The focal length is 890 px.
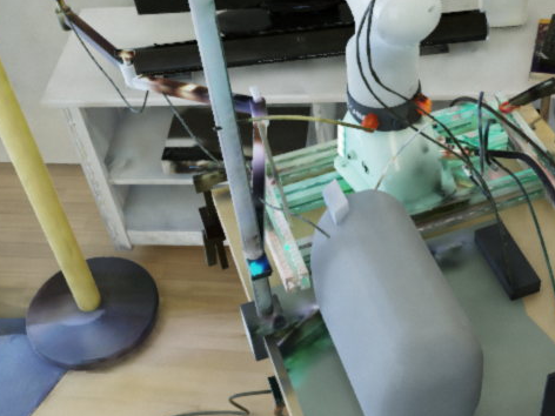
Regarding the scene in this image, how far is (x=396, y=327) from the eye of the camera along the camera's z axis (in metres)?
1.05

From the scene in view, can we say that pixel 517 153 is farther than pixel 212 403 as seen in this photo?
No

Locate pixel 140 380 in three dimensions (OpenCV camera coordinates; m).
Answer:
(-0.342, 0.431, 2.232)

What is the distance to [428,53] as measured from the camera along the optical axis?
6.447 ft

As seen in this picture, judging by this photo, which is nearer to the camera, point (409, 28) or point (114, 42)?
point (409, 28)

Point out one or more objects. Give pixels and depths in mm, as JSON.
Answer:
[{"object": "yellow post", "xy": [88, 314], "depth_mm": 2317}, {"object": "grey rounded capsule", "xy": [399, 312], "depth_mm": 1063}]

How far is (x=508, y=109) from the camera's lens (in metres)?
1.56

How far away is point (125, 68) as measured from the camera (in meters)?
1.49

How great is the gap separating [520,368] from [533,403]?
5.8 cm

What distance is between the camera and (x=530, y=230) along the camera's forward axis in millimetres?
1420

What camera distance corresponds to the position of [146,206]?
244.8 centimetres

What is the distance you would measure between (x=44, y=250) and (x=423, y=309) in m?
1.74

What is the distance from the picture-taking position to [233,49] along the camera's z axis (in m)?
1.96

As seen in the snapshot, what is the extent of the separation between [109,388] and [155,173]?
1.802ft

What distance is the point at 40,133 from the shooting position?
2.75 metres

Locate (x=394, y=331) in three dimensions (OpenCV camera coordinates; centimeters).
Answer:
(13.9, 14.7, 105.1)

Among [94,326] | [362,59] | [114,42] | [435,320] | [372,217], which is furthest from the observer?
[94,326]

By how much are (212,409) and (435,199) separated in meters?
0.98
